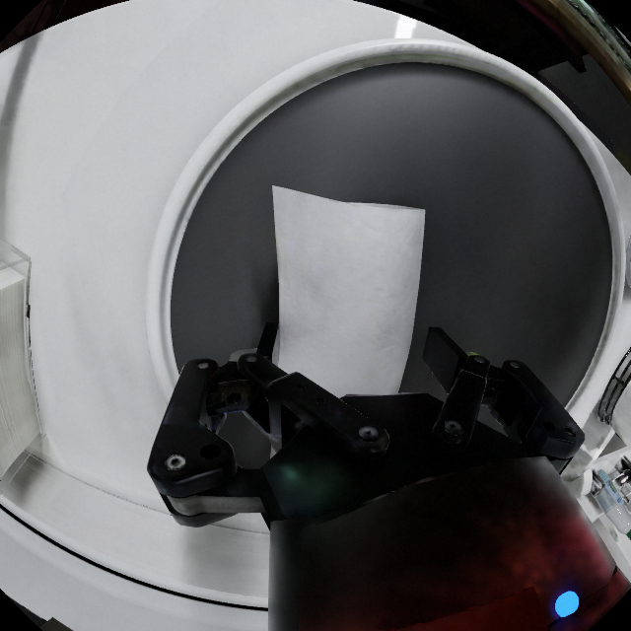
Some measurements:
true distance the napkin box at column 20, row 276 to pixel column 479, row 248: 38.2 centimeters
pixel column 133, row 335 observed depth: 20.4 centimeters
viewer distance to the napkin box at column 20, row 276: 16.1 centimeters
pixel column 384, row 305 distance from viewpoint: 13.1 centimeters
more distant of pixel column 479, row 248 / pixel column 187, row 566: pixel column 187, row 566
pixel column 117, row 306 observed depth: 19.4 centimeters
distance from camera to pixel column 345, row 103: 13.6 centimeters
